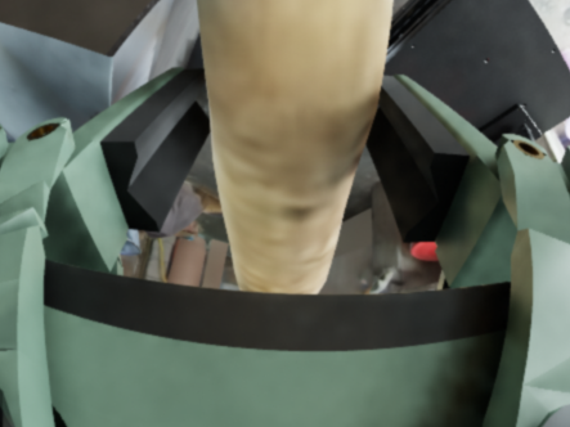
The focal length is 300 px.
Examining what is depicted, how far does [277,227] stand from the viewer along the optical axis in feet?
0.35

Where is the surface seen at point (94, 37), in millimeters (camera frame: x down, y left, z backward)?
(-149, 169, -196)

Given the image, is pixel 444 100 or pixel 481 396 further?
pixel 444 100

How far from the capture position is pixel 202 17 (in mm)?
57

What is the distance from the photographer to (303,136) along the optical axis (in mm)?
75

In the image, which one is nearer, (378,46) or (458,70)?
(378,46)

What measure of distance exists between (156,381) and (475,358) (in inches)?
0.93

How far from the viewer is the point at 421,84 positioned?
2.008 feet

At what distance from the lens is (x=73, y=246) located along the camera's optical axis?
0.152ft

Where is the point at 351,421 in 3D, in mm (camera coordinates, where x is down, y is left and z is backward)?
(14, -4, -16)

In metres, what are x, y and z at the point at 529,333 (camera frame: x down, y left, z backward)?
(0.009, -0.017, -0.015)

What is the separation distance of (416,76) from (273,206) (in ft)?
2.16

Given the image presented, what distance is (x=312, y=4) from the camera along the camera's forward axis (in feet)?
0.16

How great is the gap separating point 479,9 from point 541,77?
28.3 centimetres

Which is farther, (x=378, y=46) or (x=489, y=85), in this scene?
(x=489, y=85)

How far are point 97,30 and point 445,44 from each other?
0.62 meters

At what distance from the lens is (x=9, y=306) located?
15 millimetres

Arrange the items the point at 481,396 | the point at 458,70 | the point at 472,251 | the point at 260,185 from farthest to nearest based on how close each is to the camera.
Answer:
the point at 458,70 > the point at 260,185 > the point at 472,251 > the point at 481,396

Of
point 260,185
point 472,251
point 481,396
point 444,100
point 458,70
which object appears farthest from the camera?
point 444,100

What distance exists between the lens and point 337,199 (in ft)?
0.34

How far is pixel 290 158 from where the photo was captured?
81 millimetres

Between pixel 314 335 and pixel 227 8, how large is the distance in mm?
62
